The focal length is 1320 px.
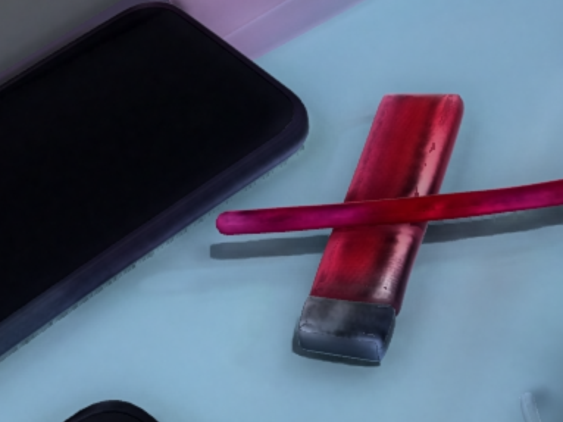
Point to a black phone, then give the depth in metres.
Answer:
(62, 133), 0.373 metres

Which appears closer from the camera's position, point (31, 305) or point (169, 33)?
point (31, 305)

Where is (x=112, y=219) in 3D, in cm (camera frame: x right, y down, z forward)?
(-4.5, 0.2, 34.8)

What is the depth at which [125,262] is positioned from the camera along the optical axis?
0.344 meters

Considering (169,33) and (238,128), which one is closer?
(238,128)

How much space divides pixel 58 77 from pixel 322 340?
0.130 metres

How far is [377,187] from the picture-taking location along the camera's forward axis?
0.340 m

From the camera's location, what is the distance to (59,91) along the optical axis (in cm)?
38.6

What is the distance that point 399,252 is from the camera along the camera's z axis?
326 mm

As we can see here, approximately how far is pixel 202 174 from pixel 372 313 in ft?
0.230

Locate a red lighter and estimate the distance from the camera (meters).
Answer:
(359, 283), 0.319 meters

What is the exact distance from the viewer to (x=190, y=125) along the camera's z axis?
0.370 meters

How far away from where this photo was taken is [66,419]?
0.305 meters

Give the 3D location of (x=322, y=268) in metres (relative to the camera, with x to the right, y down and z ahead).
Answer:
(0.010, 0.014, 0.324)

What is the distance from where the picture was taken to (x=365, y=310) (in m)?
0.314

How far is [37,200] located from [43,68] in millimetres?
56

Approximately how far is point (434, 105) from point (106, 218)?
0.094 m

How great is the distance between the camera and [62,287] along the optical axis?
333mm

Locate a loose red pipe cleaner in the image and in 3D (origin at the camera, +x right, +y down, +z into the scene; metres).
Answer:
(509, 200), at (0.056, -0.003, 0.327)

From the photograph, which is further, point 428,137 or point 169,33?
point 169,33
